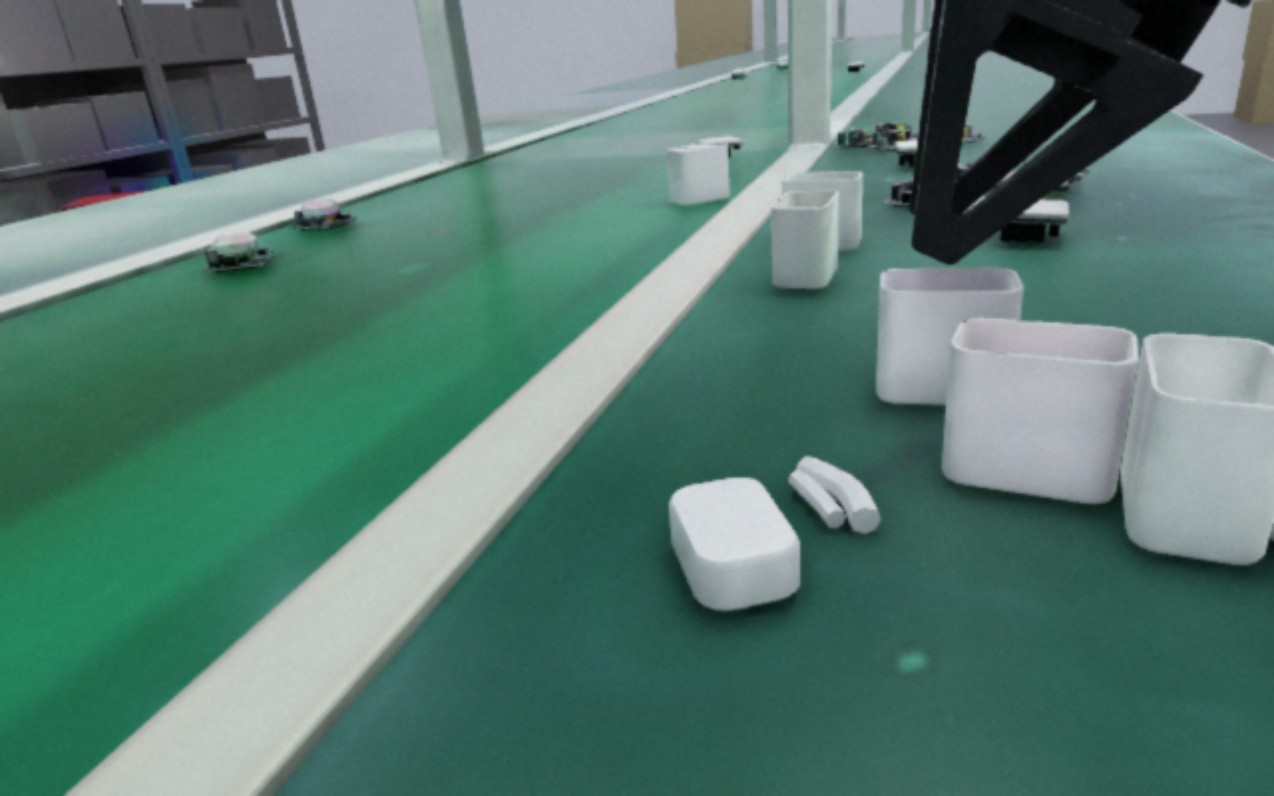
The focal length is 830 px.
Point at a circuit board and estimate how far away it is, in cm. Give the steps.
Pixel: (229, 257)
Edge pixels: (205, 252), (274, 252)
Size in pixels = 274 - 205 = 69 px
Actual size: about 4.8 cm
Distance from the camera = focal length * actual size / size in pixels = 830 * 4.8 / 69 = 57.7 cm
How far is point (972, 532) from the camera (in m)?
0.221
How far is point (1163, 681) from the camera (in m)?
0.168
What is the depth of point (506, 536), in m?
0.239
